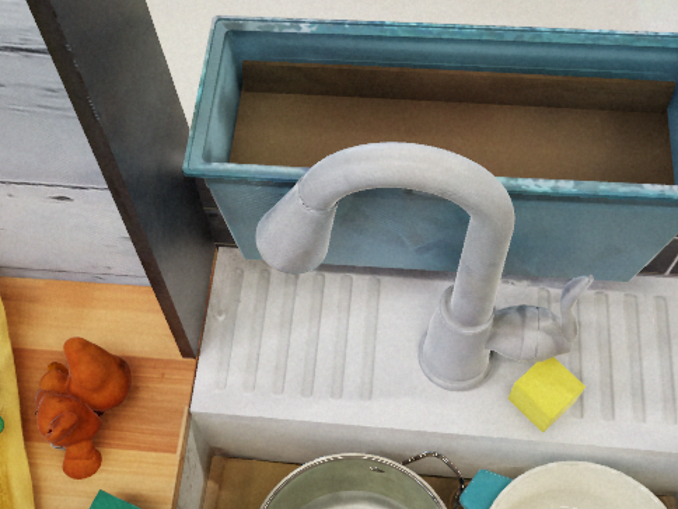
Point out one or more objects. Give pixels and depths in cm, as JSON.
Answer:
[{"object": "orange brown plush toy", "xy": [76, 404], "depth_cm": 51.5}, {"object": "gray faucet lever", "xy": [519, 342], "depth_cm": 49.8}, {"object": "yellow cube block", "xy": [538, 403], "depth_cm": 51.1}, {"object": "gray faucet spout", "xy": [490, 222], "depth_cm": 38.8}]

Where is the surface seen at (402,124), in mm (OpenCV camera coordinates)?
(35, -72, 485)

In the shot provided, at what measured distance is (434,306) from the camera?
573 millimetres

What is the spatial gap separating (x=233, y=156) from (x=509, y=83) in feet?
0.506

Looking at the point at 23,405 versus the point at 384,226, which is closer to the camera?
the point at 384,226

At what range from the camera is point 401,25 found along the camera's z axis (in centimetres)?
46.2

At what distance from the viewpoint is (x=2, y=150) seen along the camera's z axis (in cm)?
45.6

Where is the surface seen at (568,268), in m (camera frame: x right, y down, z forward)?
(0.132, 0.008, 0.511)

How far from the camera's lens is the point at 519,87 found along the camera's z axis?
0.480m

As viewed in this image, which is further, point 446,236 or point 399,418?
point 399,418

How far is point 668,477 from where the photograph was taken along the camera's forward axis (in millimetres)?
582

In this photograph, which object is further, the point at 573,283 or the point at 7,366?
the point at 7,366

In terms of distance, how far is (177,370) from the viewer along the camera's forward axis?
1.828 ft

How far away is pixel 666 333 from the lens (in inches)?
22.10

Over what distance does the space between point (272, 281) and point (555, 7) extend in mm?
1042

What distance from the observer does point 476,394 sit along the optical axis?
1.787ft

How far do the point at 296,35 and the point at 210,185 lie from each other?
9.4cm

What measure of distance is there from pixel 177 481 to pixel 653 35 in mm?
365
